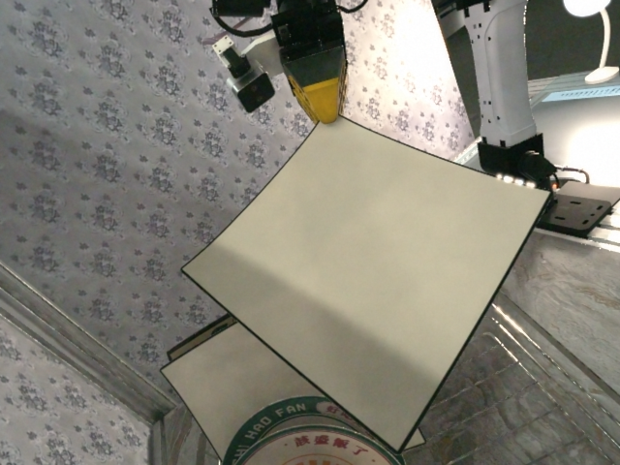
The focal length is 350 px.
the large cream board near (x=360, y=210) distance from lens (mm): 310
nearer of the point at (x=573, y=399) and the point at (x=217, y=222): point at (x=573, y=399)
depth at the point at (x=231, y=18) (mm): 628
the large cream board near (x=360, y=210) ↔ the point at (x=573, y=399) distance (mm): 264
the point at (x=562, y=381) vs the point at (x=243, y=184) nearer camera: point at (x=562, y=381)
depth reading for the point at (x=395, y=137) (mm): 835
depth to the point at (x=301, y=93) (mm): 354
